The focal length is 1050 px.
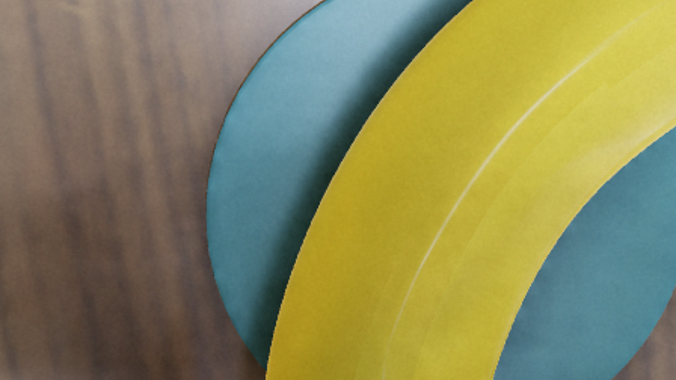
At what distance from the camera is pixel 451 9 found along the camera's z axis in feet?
0.591

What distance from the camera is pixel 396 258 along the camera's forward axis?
5.95 inches

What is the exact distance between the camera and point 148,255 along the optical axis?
0.613 feet

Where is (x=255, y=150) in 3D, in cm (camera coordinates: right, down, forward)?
(-1.4, -0.7, 18.2)

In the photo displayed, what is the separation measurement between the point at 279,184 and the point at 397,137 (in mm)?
34

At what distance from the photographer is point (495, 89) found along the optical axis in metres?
0.149

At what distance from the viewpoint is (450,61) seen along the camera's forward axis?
0.512ft

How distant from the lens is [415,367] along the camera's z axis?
0.502 ft

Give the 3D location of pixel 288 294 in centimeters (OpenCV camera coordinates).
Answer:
(-0.8, 1.6, 16.6)

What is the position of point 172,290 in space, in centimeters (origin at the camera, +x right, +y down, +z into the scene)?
(-2.9, 1.7, 18.9)

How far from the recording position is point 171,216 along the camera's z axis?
18.6cm

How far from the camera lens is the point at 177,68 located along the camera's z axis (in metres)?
0.181

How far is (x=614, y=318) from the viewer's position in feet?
0.639
